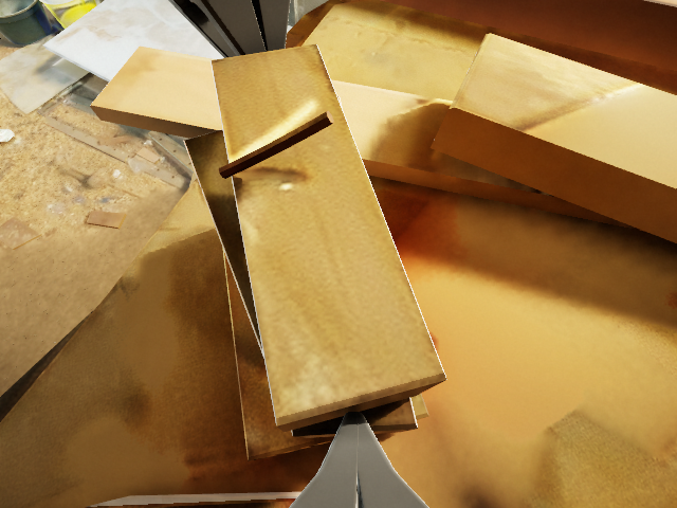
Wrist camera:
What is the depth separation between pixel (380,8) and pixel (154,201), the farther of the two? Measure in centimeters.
85.9

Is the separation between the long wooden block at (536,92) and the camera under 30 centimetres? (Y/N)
Y

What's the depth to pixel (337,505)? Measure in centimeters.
6.1

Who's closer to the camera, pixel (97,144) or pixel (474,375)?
pixel (474,375)

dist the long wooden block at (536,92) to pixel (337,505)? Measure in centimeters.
24.4

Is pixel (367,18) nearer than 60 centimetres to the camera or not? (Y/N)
Y

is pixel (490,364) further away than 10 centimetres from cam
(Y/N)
Y

